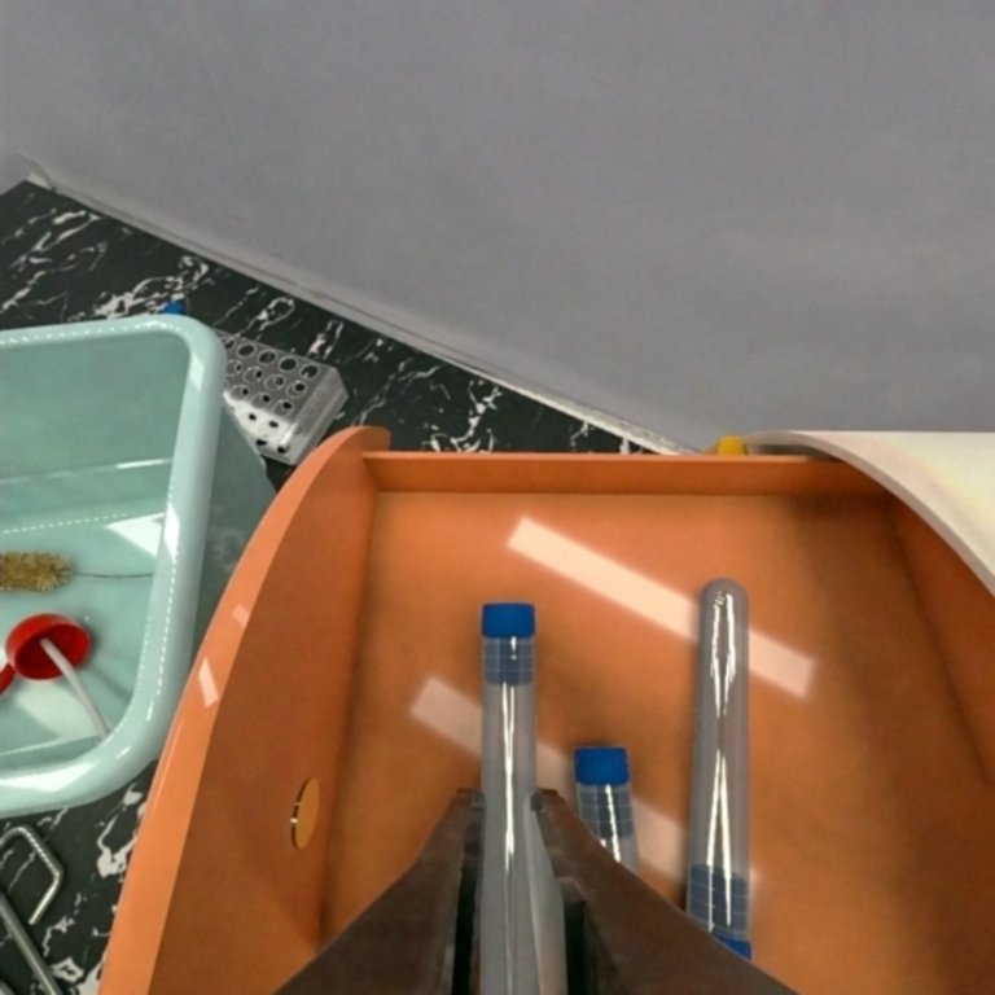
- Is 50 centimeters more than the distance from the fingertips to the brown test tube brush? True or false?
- True.
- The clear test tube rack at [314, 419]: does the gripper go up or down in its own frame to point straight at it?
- Down.
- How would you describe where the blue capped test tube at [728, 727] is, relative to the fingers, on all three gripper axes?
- Right by 5.1 centimeters, up by 0.0 centimeters, forward by 1.1 centimeters.
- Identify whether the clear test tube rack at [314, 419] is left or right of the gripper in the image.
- Left.
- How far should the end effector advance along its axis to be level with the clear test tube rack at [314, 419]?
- 29.2 centimeters.
